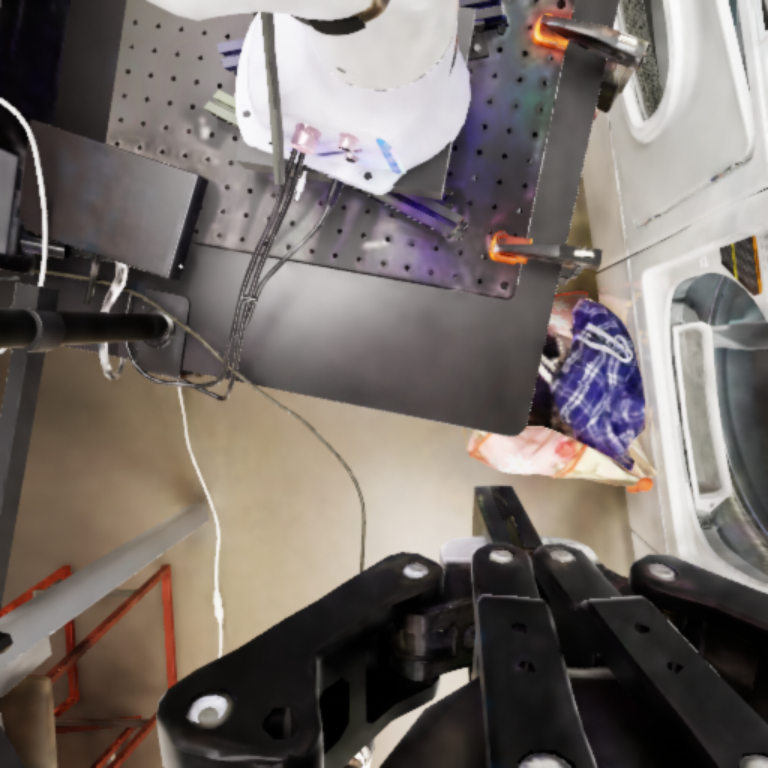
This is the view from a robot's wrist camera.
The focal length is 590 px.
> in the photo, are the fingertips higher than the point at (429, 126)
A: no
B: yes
A
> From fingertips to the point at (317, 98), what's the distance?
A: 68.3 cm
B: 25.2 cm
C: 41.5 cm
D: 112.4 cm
C
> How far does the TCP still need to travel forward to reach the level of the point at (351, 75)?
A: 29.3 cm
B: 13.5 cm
A
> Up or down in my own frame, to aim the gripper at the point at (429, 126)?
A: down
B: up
B
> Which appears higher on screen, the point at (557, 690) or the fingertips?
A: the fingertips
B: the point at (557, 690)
A
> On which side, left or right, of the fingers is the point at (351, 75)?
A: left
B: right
A
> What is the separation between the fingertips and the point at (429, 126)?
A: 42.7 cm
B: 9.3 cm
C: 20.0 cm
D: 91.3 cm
A
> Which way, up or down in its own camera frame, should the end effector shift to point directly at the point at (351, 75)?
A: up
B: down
A
